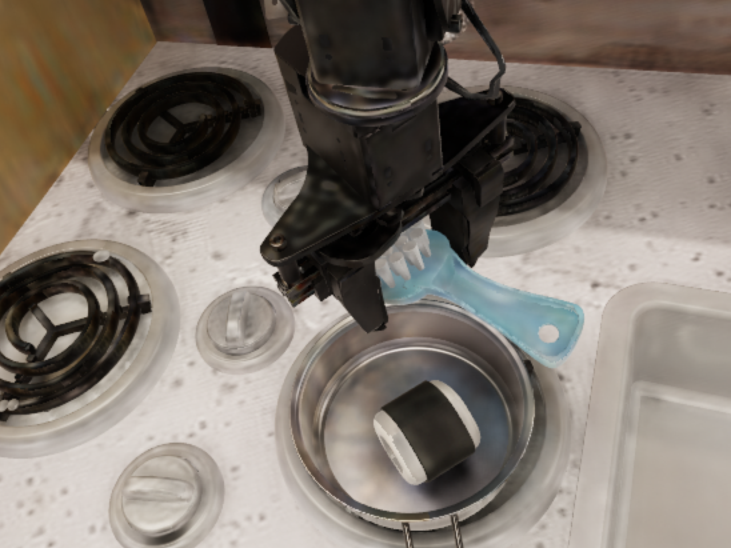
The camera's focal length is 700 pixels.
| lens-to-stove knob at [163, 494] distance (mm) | 298 |
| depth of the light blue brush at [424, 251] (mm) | 274 |
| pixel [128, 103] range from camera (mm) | 479 |
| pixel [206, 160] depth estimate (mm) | 436 |
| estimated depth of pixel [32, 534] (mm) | 317 |
